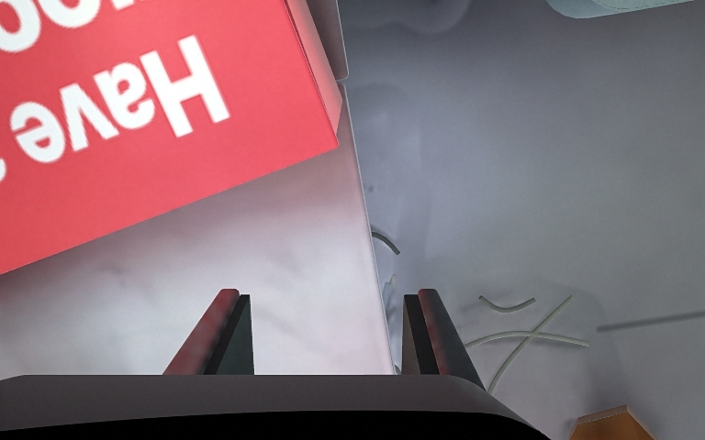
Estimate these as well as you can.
Q: Is the point at column 84, row 37 more distant from the camera than 40 cm?
[a] No
[b] Yes
A: a
Q: How far are the point at column 253, row 35 and the point at column 84, row 37 from each other?
[a] 5.3 cm
[b] 2.8 cm
A: a
Q: Report the depth value at the point at column 211, row 126.
[a] 18.2 cm
[b] 10.8 cm
A: a
Q: From the camera, how far is the point at column 0, row 56?
[a] 28.5 cm
[b] 17.6 cm
[c] 46.0 cm
[d] 74.3 cm
A: b
Q: the point at column 253, row 35 further from lens than the point at column 431, row 337
[a] No
[b] Yes
A: b
Q: what depth is the point at column 162, row 64 at
[a] 31.6 cm
[b] 9.9 cm
[c] 17.7 cm
A: c
Q: What is the true 3D distance from the point at column 0, row 56 to the point at column 54, row 133?
[a] 2.8 cm
[b] 6.1 cm
A: a
Q: What's the camera's distance to the point at column 54, row 133?
[a] 12.3 cm
[b] 18.3 cm
A: b
